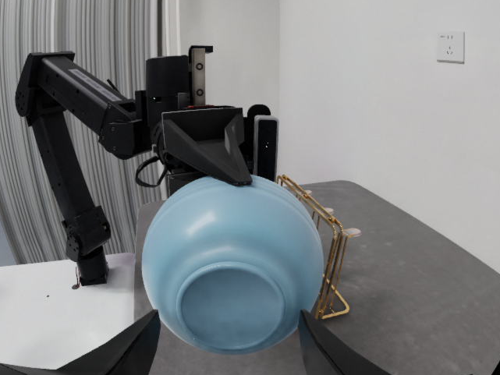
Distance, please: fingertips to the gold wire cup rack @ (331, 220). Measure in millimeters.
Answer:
~277 millimeters
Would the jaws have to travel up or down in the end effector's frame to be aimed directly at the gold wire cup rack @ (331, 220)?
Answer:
down
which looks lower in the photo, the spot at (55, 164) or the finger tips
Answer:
the finger tips
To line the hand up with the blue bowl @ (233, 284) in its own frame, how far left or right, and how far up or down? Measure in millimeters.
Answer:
2 millimeters right; 16 millimeters up
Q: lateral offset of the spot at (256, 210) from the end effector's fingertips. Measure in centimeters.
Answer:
1.2 centimeters right
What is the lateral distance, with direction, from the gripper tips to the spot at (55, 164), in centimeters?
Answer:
30.5 centimeters left
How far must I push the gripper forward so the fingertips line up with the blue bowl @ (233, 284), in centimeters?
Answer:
~0.9 centimeters
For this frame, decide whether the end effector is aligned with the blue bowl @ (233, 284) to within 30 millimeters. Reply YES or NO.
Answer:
YES
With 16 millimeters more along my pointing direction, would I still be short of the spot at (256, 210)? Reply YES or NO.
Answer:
YES
